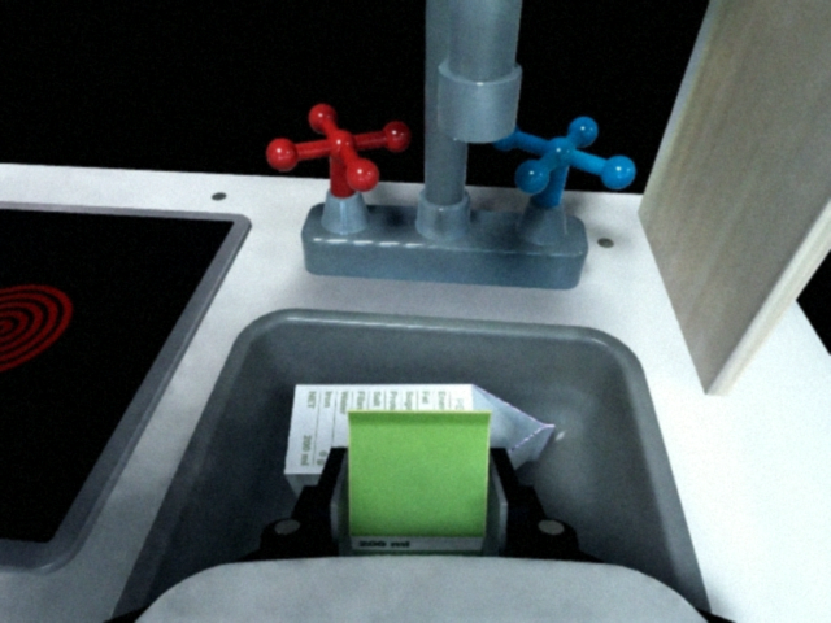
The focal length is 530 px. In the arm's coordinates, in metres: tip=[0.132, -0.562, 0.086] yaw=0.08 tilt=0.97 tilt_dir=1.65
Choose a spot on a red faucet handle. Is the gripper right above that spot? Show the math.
Red faucet handle: pixel (360, 177)
Going straight down, the gripper lands at: (417, 549)
Gap right in the image ≈ -0.022 m
Gap up in the image ≈ 0.091 m
Image right, in the arm's axes = (cos(yaw), sin(yaw)) = (cos(0.08), sin(0.08)) = (0.997, 0.080)
Image up, in the arm's axes = (-sin(yaw), cos(yaw)) = (-0.080, 0.997)
Move = gap right · image right + gap up · image up = -0.022 · (0.997, 0.080) + 0.091 · (-0.080, 0.997) = (-0.029, 0.089) m
Target = tip + move = (0.132, -0.562) + (-0.029, 0.089) = (0.103, -0.473) m
Distance to move = √((-0.029)² + 0.089²) = 0.094 m
Lined up (within 0.02 m)? 0.094 ≥ 0.02, so no
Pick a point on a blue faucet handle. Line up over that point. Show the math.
Blue faucet handle: pixel (584, 130)
Going straight down, the gripper lands at: (417, 549)
Gap right in the image ≈ 0.069 m
Gap up in the image ≈ 0.126 m
Image right, in the arm's axes = (cos(yaw), sin(yaw)) = (cos(0.08), sin(0.08)) = (0.997, 0.080)
Image up, in the arm's axes = (-sin(yaw), cos(yaw)) = (-0.080, 0.997)
Move = gap right · image right + gap up · image up = 0.069 · (0.997, 0.080) + 0.126 · (-0.080, 0.997) = (0.059, 0.131) m
Target = tip + move = (0.132, -0.562) + (0.059, 0.131) = (0.191, -0.431) m
Distance to move = √(0.059² + 0.131²) = 0.144 m
Already lined up (within 0.02 m)? 0.144 ≥ 0.02, so no
